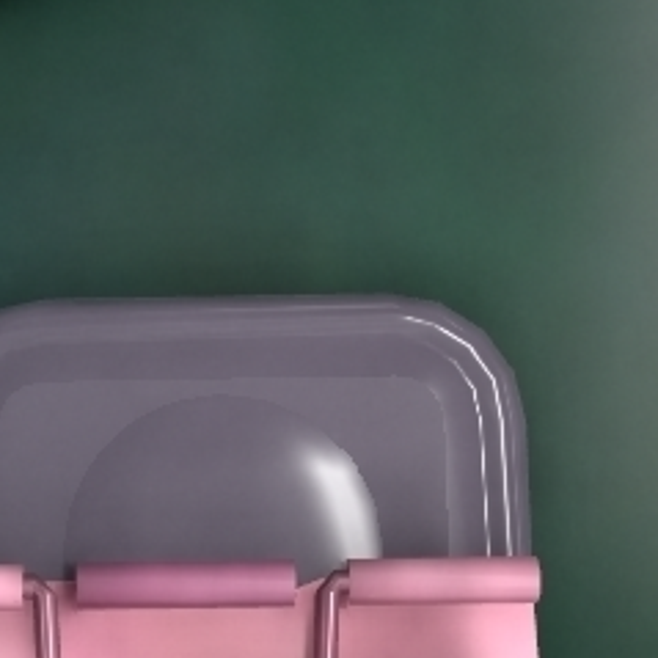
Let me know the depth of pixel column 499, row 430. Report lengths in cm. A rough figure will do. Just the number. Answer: 12
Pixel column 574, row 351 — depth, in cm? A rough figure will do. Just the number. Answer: 14
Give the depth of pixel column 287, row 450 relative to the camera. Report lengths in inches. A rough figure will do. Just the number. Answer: 5
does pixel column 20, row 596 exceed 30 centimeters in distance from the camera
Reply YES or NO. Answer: NO
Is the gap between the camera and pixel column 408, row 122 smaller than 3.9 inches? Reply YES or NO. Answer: NO
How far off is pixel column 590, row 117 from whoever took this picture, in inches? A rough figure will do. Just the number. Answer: 5
